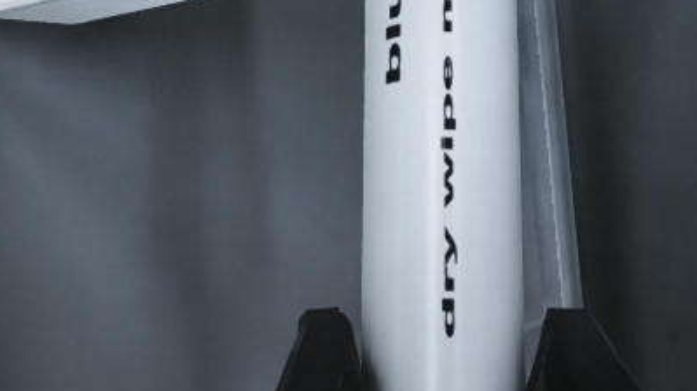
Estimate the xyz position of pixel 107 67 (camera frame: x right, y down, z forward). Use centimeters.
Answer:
(-5.6, -3.0, 24.5)

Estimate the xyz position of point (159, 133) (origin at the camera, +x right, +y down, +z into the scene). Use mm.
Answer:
(-46, -15, 257)

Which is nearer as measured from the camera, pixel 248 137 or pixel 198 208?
pixel 198 208

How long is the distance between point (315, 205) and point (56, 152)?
9.7 cm

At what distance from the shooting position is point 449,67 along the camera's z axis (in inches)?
4.02

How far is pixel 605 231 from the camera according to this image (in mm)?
828

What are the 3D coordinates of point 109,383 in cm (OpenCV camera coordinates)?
(-5.4, 4.2, 23.5)

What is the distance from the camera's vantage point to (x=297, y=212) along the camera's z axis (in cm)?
30.2

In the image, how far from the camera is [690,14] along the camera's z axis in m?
0.79

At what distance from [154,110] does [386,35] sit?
0.523 ft

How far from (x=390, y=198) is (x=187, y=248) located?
6.54 inches

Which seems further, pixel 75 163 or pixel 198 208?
pixel 198 208

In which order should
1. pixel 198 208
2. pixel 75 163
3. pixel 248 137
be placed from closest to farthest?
pixel 75 163, pixel 198 208, pixel 248 137

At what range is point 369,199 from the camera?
105mm

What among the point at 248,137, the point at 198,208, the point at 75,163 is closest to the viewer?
the point at 75,163

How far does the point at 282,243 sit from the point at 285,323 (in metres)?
0.02

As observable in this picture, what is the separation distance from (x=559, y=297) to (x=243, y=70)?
20.7 centimetres

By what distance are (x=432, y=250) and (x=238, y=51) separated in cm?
19.6

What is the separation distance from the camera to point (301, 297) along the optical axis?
0.30 meters

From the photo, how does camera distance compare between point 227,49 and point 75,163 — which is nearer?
point 75,163

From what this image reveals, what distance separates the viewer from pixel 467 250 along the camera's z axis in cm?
9.9

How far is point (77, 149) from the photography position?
9.24 inches

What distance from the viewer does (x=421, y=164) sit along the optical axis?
101 millimetres
